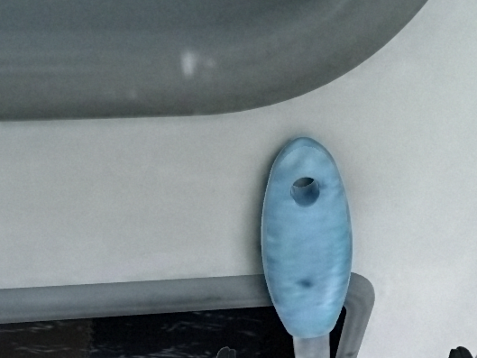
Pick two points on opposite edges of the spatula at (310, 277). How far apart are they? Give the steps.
Physical span: about 1.9 cm
Edge pixels: (266, 281), (350, 275)
Apparent span = sqrt((350 - 266)^2 + (281 - 275)^2) = 84 px
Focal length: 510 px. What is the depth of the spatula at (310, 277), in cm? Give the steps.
Depth = focal length * physical span / apparent span = 510 * 1.9 / 84 = 11.5 cm
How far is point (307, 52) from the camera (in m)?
0.076
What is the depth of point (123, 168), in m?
0.097
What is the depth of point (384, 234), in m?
0.120
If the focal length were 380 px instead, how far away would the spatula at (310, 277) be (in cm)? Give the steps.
Depth = focal length * physical span / apparent span = 380 * 1.9 / 84 = 8.6 cm
